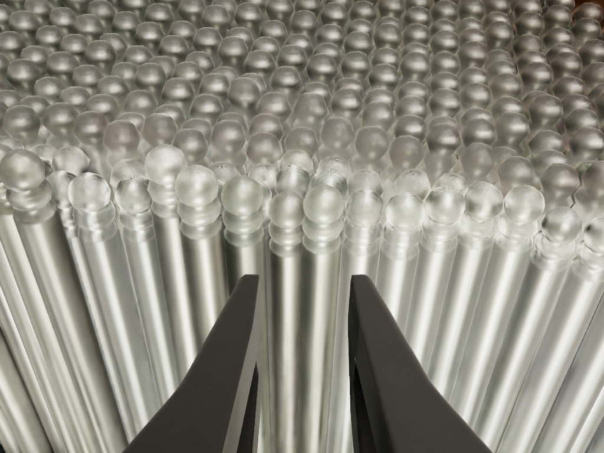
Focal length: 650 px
Q1. Tell me which of the surface at (181, 414) and the surface at (123, 276) is more distant from the lens.
A1. surface at (123, 276)

Q2. Tell me which of the metallic rod at (313, 408) and the surface at (51, 202) is more distant from the lens.
A2. metallic rod at (313, 408)

Q3. Tell me which of the surface at (311, 148) and the surface at (522, 400) is more distant from the lens.
A3. surface at (522, 400)

Q4. Tell me which of the surface at (226, 9) and the surface at (252, 134) is more distant from the lens.
A4. surface at (226, 9)

Q5. What distance is there between the metallic rod at (313, 408) and the surface at (226, 9), in millimeters? Just the number.
A5. 127

